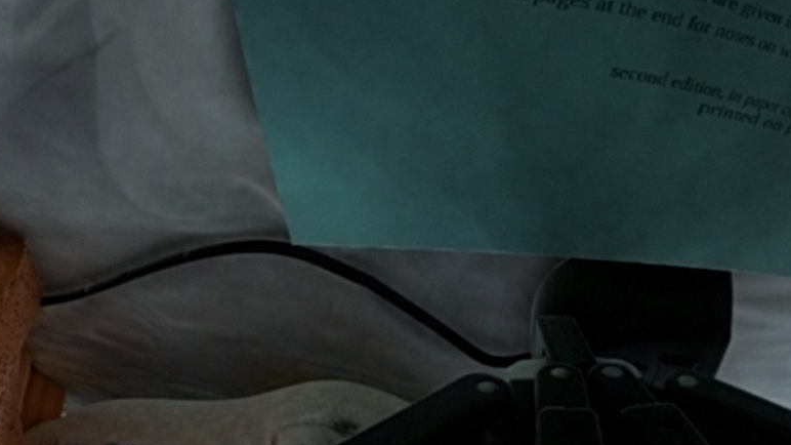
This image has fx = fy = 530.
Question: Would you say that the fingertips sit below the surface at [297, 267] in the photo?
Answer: Yes.

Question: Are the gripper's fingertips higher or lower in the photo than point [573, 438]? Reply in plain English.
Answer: The gripper's fingertips are higher in the photo.

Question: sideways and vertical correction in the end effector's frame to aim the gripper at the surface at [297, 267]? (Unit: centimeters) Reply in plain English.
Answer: Aligning the claw with the surface at [297, 267] in gripper coordinates takes 9.4 cm left and 1.5 cm up.

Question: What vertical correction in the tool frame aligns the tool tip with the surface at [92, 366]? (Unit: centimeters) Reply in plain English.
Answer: In gripper coordinates, the vertical delta from the gripper's pointing axis to the surface at [92, 366] is 8.2 cm down.

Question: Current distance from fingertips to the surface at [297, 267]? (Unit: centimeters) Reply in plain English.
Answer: From the end effector fingertips to the surface at [297, 267] it is 10.2 cm.

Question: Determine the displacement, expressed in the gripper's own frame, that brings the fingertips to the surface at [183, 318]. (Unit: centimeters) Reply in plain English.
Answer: The TCP reaches the surface at [183, 318] after a tool-frame translation of 17.3 cm left, 2.3 cm down and 7.2 cm forward.

